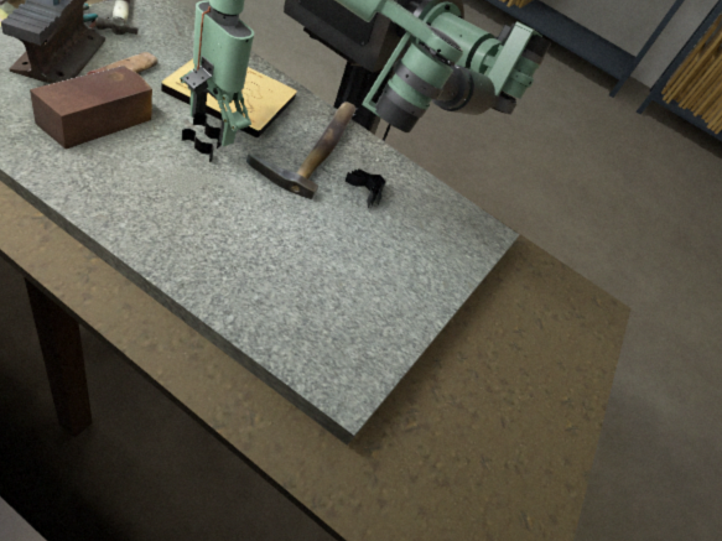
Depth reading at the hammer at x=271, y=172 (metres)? about 0.975m
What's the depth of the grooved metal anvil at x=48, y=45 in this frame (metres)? about 0.972m
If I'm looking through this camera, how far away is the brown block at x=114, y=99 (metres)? about 0.909m
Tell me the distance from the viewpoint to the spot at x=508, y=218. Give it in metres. about 2.662m
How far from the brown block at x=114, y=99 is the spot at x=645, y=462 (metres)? about 2.017m
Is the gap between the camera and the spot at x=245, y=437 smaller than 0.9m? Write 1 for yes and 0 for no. 1
